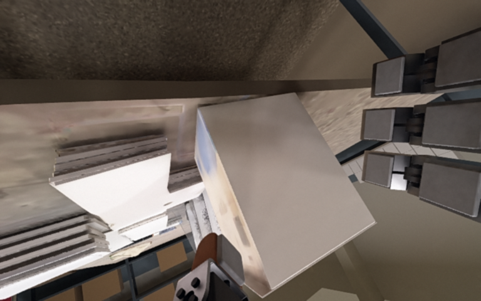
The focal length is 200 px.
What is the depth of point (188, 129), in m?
0.20
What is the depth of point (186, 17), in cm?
79.6
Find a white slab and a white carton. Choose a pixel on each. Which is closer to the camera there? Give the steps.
White slab: pixel (14, 290), depth ≈ 26.7 cm
White carton: pixel (298, 217), depth ≈ 14.8 cm
Depths: 14.8 < 26.7
Answer: white carton
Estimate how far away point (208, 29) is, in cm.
88.0
